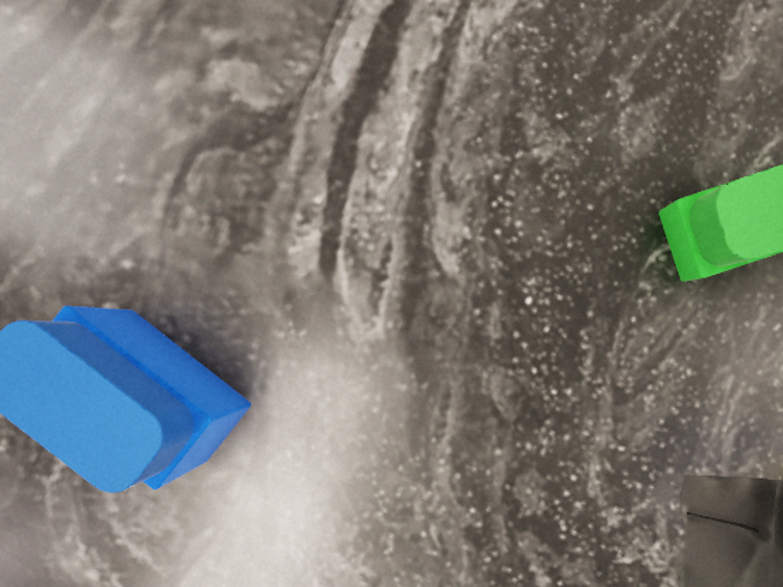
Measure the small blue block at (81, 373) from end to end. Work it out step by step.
Physical size: about 7.4 cm
Opposite edges: (15, 321), (198, 465)
Apparent size = sqrt((198 - 15)^2 + (465 - 321)^2) = 233 px
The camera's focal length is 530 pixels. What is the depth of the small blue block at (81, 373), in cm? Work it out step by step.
Distance from the camera = focal length * physical size / apparent size = 530 * 7.4 / 233 = 16.8 cm
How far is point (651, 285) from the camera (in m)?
0.22
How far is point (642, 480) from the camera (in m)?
0.22
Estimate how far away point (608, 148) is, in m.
0.22
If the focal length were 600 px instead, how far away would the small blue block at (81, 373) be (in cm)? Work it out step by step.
Distance from the camera = focal length * physical size / apparent size = 600 * 7.4 / 233 = 19.1 cm
